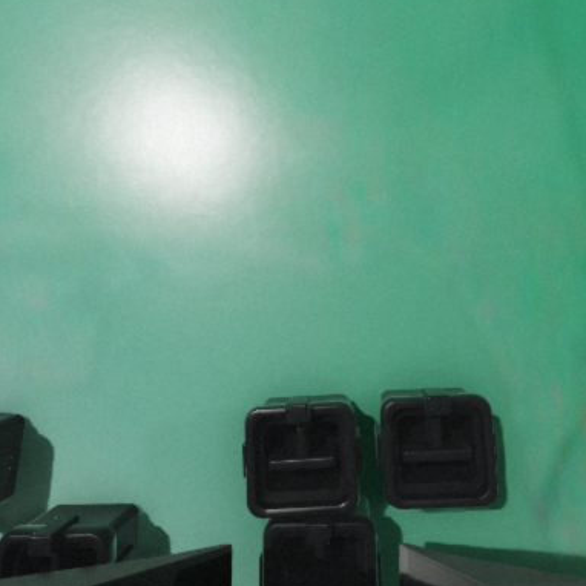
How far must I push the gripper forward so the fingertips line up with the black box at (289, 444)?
16 mm
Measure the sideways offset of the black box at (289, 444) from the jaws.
Left 9 mm
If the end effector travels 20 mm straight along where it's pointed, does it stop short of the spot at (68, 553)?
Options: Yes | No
No
